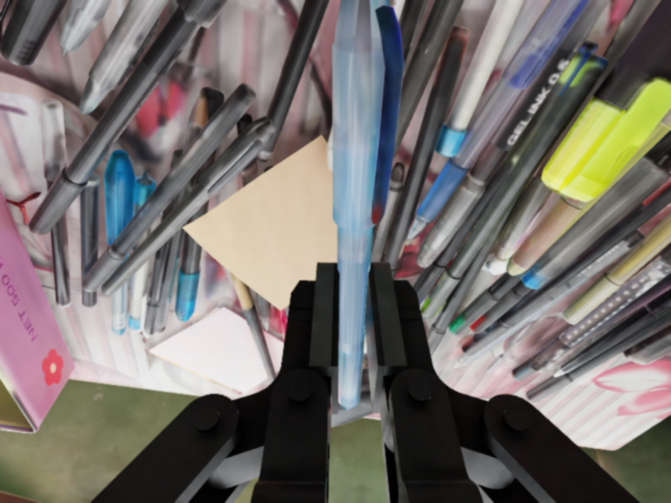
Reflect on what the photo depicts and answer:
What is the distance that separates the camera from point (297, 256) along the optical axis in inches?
8.63

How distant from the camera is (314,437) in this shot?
0.255 feet

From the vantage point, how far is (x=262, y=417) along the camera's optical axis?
86 mm

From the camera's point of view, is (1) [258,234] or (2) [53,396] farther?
(2) [53,396]

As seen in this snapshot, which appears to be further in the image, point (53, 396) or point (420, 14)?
point (53, 396)

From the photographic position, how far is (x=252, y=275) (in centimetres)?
21.9

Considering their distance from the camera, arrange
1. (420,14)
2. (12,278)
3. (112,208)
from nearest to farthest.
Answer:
(420,14) → (112,208) → (12,278)

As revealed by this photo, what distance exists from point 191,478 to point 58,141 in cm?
17.3

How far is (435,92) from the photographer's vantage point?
164mm

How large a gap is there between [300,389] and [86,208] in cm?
17.7

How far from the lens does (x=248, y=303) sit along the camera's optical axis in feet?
0.811

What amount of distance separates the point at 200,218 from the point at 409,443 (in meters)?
0.145

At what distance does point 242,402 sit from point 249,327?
0.583ft

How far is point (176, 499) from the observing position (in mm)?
70

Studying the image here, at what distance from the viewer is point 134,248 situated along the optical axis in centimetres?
22.0

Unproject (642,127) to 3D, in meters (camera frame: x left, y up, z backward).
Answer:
(-0.115, 0.046, -0.151)

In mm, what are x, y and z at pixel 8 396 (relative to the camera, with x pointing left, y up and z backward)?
(232, -102, -286)
